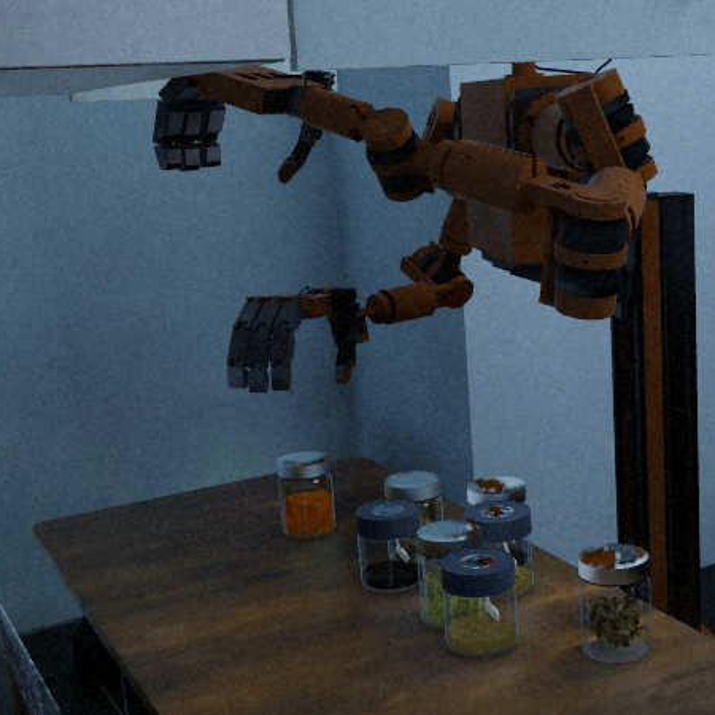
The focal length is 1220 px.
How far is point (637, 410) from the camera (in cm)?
217.9
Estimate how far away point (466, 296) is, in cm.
260.7
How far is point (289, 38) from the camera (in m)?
1.094
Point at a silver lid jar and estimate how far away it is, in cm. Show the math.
Pixel: (310, 506)
Edges: (304, 479), (310, 536)
Apparent size = sqrt((310 - 304)^2 + (536 - 479)^2) = 57 px
Physical size ≈ 9.0 cm
Depth = focal length * physical size / apparent size = 1220 * 9.0 / 57 = 192.6 cm
